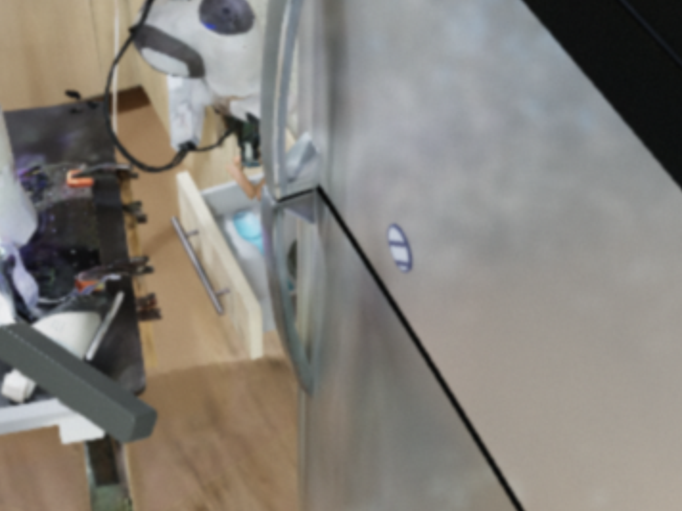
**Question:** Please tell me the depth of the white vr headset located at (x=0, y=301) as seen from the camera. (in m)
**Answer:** 1.77

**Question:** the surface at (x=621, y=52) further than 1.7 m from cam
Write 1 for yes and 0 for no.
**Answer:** 0

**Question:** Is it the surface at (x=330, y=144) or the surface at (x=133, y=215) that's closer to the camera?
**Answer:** surface at (x=330, y=144)

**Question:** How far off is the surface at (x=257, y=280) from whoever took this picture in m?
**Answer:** 1.96

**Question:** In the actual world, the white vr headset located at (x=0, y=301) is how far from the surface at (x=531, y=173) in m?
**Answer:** 1.01

